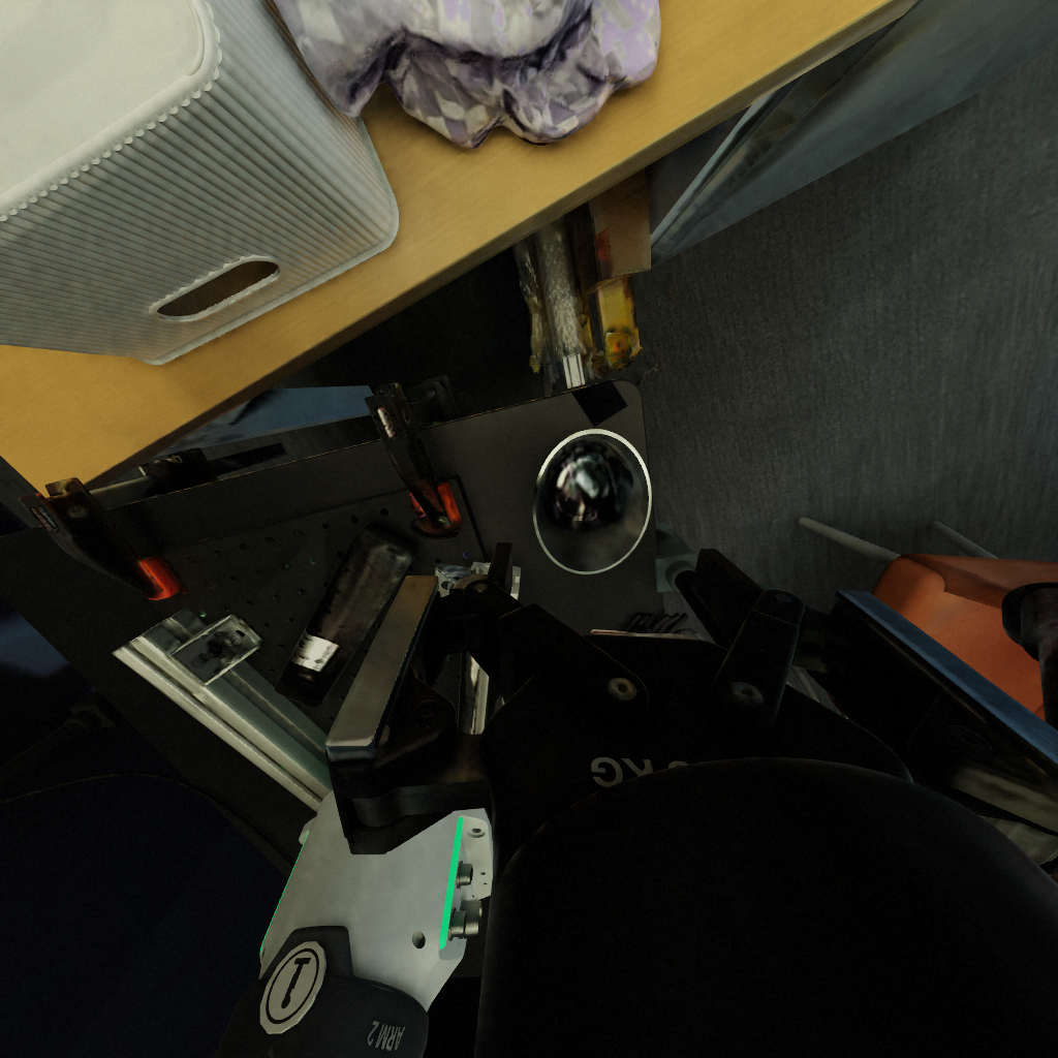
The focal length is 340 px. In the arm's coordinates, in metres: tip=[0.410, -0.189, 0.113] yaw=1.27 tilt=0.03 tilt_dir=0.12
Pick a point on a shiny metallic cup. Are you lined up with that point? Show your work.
Shiny metallic cup: at (588, 499)
Going straight down, the gripper lands at: (578, 492)
Offset right in the image ≈ 0.008 m
Offset up in the image ≈ -0.006 m
Image right, in the arm's axes = (cos(yaw), sin(yaw)) = (cos(1.27), sin(1.27)) = (0.296, 0.955)
Image up, in the arm's axes = (-sin(yaw), cos(yaw)) = (-0.955, 0.296)
Move = offset right × image right + offset up × image up = 0.008 × (0.296, 0.955) + (-0.006) × (-0.955, 0.296) = (0.008, 0.006) m
Target = tip + move = (0.410, -0.189) + (0.008, 0.006) = (0.418, -0.183) m
Length of the move = √(0.008² + 0.006²) = 0.010 m
Lined up (within 0.02 m)? 0.010 < 0.02, so yes
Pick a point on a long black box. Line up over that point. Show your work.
Long black box: at (306, 677)
Going straight down, the gripper lands at: (578, 492)
Offset right in the image ≈ -0.231 m
Offset up in the image ≈ -0.163 m
Image right, in the arm's axes = (cos(yaw), sin(yaw)) = (cos(1.27), sin(1.27)) = (0.296, 0.955)
Image up, in the arm's axes = (-sin(yaw), cos(yaw)) = (-0.955, 0.296)
Move = offset right × image right + offset up × image up = -0.231 × (0.296, 0.955) + (-0.163) × (-0.955, 0.296) = (0.087, -0.269) m
Target = tip + move = (0.410, -0.189) + (0.087, -0.269) = (0.497, -0.458) m
Length of the move = √(0.087² + (-0.269)²) = 0.283 m
Lined up before moving (within 0.02 m)? 0.283 ≥ 0.02, so no
